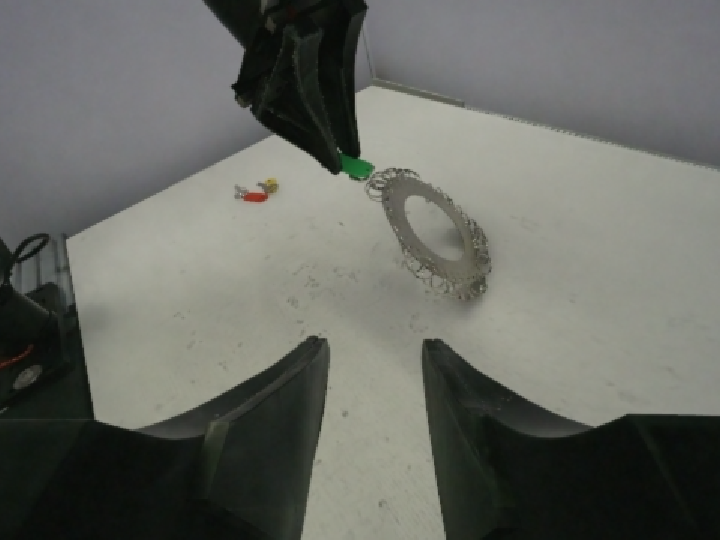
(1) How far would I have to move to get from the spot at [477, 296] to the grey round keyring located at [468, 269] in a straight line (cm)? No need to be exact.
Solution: 3
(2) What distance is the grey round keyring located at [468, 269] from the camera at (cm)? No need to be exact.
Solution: 37
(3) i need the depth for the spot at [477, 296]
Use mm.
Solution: 365
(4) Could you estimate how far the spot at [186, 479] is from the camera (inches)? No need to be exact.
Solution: 2
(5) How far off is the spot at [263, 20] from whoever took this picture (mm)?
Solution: 232
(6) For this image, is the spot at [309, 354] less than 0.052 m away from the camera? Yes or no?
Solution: No
